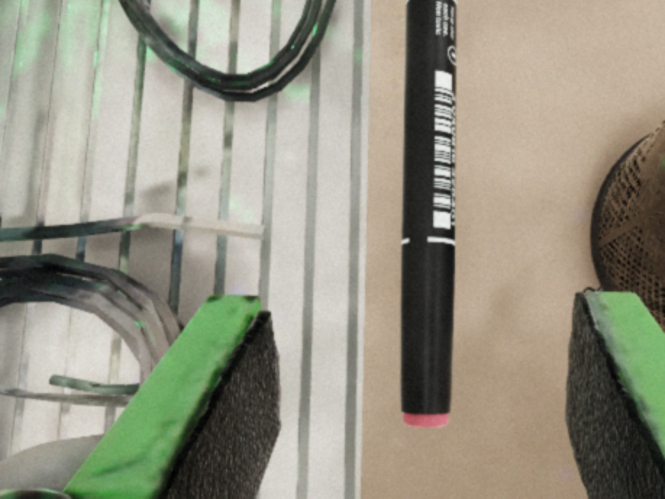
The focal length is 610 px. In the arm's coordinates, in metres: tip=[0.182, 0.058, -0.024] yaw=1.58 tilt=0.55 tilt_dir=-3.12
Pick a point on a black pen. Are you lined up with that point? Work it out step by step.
Black pen: pixel (417, 308)
Where the gripper would land: (426, 354)
Gap right in the picture ≈ -0.002 m
Gap up in the picture ≈ 0.008 m
Picture right, in the arm's axes = (cos(yaw), sin(yaw)) = (cos(1.58), sin(1.58)) = (-0.009, 1.000)
Picture up, in the arm's axes = (-sin(yaw), cos(yaw)) = (-1.000, -0.009)
Move = gap right · picture right + gap up · picture up = -0.002 · (-0.009, 1.000) + 0.008 · (-1.000, -0.009) = (-0.008, -0.002) m
New position = tip + move = (0.182, 0.058) + (-0.008, -0.002) = (0.174, 0.056) m
Distance to move = √((-0.008)² + (-0.002)²) = 0.008 m
Lined up (within 0.02 m)? 0.008 < 0.02, so yes
